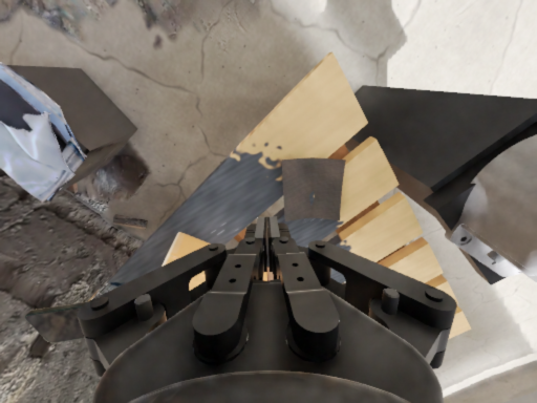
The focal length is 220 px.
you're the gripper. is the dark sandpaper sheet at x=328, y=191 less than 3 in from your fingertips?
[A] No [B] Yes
[A]
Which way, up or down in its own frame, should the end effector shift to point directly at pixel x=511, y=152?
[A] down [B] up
[B]
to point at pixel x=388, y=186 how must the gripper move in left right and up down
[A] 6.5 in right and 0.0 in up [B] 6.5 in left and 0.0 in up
[A]
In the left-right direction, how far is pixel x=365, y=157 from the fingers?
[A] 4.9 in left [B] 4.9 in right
[B]
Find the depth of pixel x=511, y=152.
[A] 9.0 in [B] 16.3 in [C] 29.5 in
[A]
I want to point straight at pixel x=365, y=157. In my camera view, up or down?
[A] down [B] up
[B]
